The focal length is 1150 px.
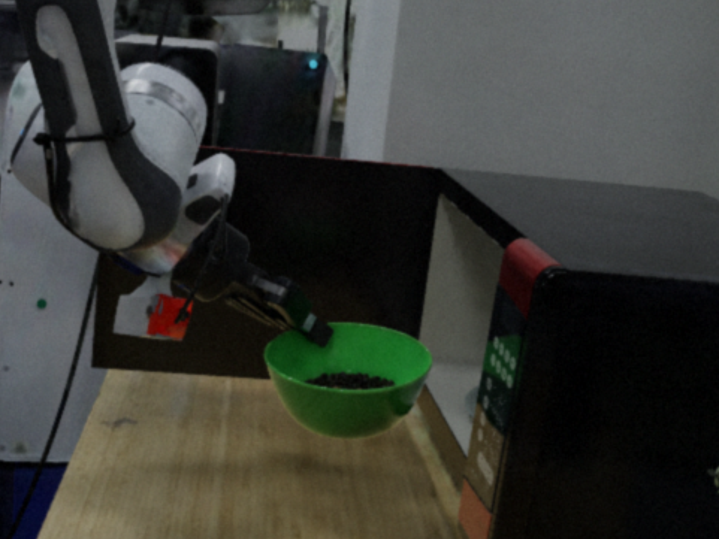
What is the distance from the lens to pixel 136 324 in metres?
1.04

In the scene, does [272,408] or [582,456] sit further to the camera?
[272,408]

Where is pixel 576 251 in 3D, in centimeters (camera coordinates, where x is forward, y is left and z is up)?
(94.3, -17.5, 1.5)

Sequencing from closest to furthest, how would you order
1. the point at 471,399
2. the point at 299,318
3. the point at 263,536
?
the point at 263,536 → the point at 299,318 → the point at 471,399

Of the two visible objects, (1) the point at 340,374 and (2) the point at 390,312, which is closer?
(1) the point at 340,374

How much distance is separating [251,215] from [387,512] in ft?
1.26

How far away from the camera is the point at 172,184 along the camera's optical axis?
0.91m

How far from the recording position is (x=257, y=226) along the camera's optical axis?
4.265ft

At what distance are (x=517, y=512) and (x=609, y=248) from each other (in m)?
0.23

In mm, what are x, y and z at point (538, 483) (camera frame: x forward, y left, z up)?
(909, -140, -167)

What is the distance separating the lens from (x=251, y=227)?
1.30 metres

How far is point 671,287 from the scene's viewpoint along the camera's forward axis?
0.88 m

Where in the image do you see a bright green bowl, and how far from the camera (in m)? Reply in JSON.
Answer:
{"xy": [302, 374], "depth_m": 1.135}

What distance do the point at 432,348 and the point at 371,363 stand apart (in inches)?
8.88

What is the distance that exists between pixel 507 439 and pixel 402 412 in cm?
16.5

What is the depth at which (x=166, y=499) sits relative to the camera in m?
1.08

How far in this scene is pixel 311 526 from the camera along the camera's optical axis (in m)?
1.05

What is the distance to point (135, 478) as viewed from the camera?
43.85 inches
